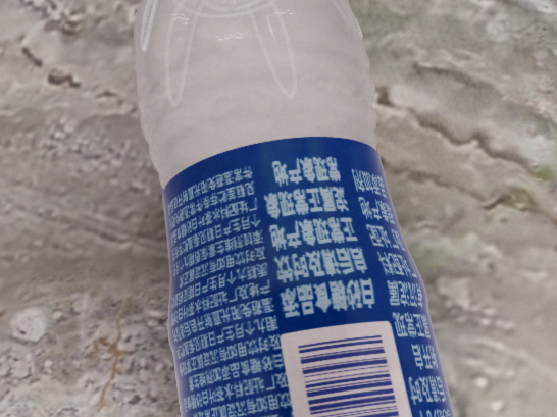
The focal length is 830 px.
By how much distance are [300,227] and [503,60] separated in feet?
0.377

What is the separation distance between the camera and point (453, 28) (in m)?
0.273

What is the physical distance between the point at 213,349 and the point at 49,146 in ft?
0.368

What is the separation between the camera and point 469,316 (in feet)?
0.805

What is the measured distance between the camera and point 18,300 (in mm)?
252

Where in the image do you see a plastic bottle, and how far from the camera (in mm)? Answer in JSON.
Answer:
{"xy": [240, 108], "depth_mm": 200}

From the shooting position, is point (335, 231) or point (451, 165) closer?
point (335, 231)

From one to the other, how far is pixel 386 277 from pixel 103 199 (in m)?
0.107

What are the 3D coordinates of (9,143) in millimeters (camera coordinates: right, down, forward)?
(-88, -21, 268)

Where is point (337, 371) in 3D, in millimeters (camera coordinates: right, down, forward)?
(12, 34, 179)

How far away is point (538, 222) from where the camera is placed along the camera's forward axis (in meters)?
0.253

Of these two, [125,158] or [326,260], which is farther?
[125,158]

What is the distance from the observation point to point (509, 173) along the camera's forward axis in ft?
0.845

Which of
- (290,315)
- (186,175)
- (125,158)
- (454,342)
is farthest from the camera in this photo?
(125,158)

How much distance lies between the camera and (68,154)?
0.872 feet

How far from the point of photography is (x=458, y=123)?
263 mm

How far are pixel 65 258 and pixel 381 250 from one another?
108 millimetres

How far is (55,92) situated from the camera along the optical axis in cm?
27.3
